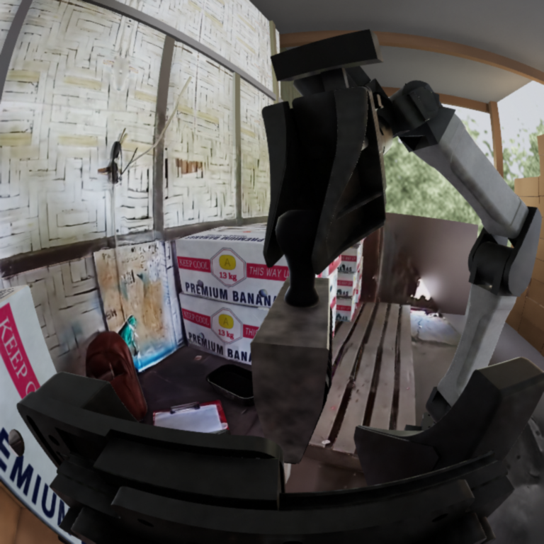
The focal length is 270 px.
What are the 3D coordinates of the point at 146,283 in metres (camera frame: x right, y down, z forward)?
(-0.467, 0.044, 0.921)

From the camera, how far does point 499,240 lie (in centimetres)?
29.9

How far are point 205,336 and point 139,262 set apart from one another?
15.77 inches

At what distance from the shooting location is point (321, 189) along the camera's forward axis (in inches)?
8.10

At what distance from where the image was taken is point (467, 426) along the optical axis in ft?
0.142

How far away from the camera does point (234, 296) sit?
94.4 centimetres

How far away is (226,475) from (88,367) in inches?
34.12

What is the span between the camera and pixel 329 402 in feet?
4.459

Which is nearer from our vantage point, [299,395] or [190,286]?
[299,395]

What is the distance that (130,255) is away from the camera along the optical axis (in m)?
0.837

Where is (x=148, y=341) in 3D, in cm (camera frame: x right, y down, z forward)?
(-48.5, 27.4, 94.5)

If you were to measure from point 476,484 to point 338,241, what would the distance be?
150 millimetres

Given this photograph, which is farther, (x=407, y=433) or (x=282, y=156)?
(x=282, y=156)

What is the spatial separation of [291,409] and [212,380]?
31.98 inches

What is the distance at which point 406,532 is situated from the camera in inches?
0.80

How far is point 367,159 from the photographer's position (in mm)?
164

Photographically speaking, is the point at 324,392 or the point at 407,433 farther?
the point at 324,392
